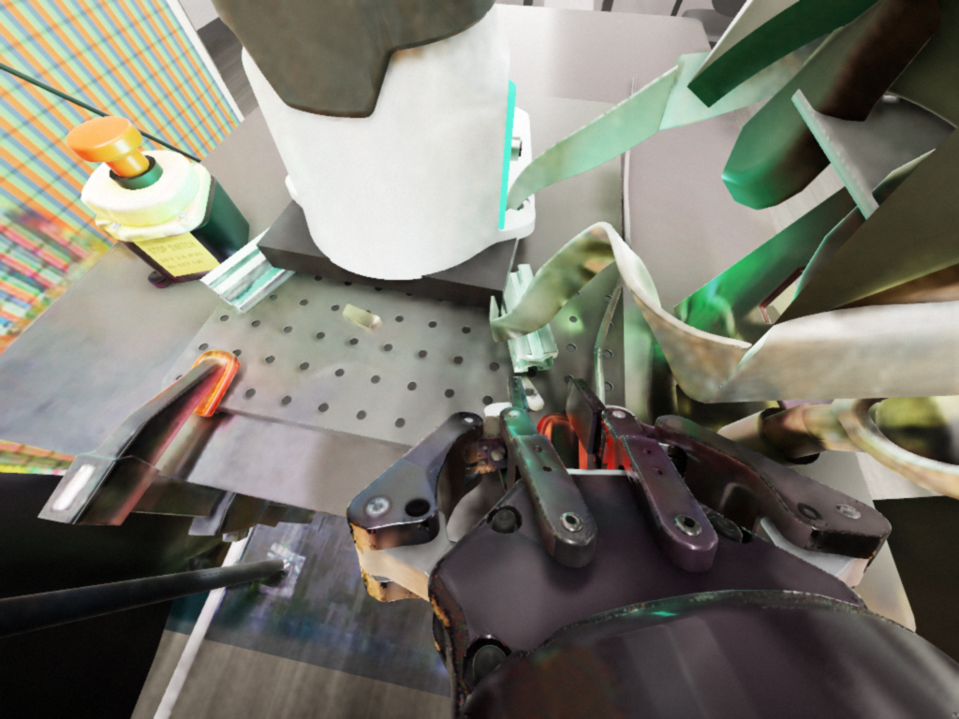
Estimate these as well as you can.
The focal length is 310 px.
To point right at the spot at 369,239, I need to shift 9.8 centimetres to the left and 7.9 centimetres up.
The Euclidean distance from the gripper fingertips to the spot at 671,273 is 19.7 centimetres.
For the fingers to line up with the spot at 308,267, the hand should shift 15.5 centimetres to the left.
